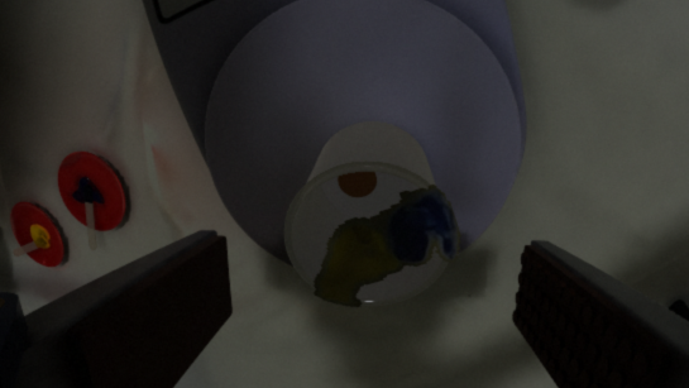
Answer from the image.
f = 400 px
The side offset from the fingertips to the red dish at pixel (82,169) works out to 7.6 inches left.
To face the spot at (183,3) head-on, the hand should translate 3.4 inches left and 4.0 inches up.
Before approaching the spot at (396,355), the arm must first move 0.6 inches right and 5.0 inches down.
To be in line with the blue tipped stirring stick at pixel (92,240), the fingertips should slide 7.9 inches left.
In the wrist view, the vertical jog that puts the tool tip in line with the red dish at pixel (82,169) is 1.0 inches up.
From the fingertips, the distance to the clear plastic cup at pixel (374,243) comes to 1.1 inches.
Along the tool axis, the spot at (396,355) sits beyond the tool tip by 6.9 inches.
